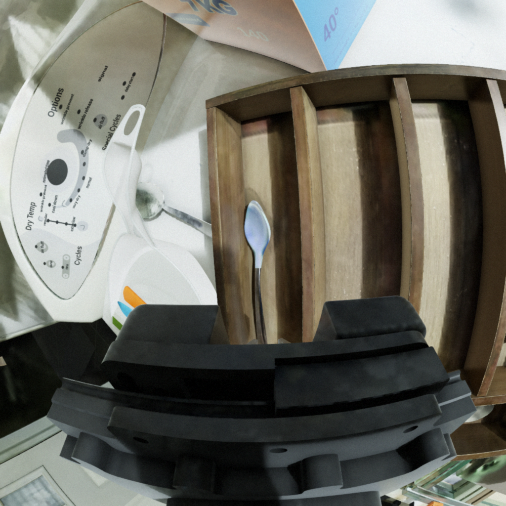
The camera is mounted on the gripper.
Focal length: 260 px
Distance from the end of the fingers to the metal spoon @ (151, 198), please.
Answer: Right now, the metal spoon @ (151, 198) is 212 mm from the gripper tips.
sideways and vertical correction to aim the gripper at the small light blue spoon @ (253, 230)?
Answer: Centering the claw on the small light blue spoon @ (253, 230) means moving it 10 mm left and 32 mm up.
What's the fingertip-to-target distance if the target is the surface at (49, 53)?
Answer: The gap from the gripper tips to the surface at (49, 53) is around 344 mm.
gripper to the surface at (470, 66): go left or go right?
Answer: Relative to my fingers, the surface at (470, 66) is on my right.
For the tool to point directly at the surface at (266, 88), does it move up or down in the camera picture?
Answer: Judging by the wrist camera, the tool tip reaches alignment with the surface at (266, 88) by moving up.
